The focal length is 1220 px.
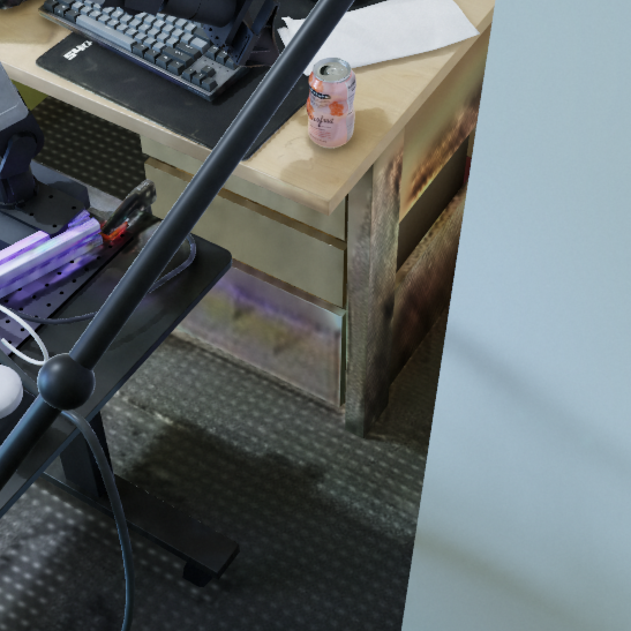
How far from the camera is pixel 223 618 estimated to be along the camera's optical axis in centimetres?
214.0

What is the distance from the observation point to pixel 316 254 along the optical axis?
6.978 feet

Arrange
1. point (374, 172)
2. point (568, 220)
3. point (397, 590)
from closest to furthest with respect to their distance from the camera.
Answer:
1. point (568, 220)
2. point (374, 172)
3. point (397, 590)

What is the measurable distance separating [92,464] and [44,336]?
586 millimetres

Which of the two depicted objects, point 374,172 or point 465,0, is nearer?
point 374,172

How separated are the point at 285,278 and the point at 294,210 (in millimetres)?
188

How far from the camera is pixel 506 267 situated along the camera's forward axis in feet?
3.28

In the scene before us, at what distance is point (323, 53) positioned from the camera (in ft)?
6.24

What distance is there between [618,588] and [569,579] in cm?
5.8

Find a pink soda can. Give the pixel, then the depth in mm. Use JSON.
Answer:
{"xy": [338, 125], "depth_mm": 1747}

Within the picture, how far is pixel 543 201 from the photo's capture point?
3.035 ft

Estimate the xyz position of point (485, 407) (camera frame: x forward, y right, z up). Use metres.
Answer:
(1.156, 0.161, -0.087)

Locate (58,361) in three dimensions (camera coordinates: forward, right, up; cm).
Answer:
(109.5, -23.0, -4.1)

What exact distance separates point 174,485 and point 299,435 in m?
0.26

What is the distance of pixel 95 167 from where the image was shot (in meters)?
2.89

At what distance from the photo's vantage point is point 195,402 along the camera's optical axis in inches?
96.31

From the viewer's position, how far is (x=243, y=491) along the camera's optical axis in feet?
7.58

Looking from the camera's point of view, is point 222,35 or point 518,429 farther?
point 222,35

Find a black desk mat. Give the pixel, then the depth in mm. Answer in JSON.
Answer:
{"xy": [177, 110], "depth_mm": 1829}
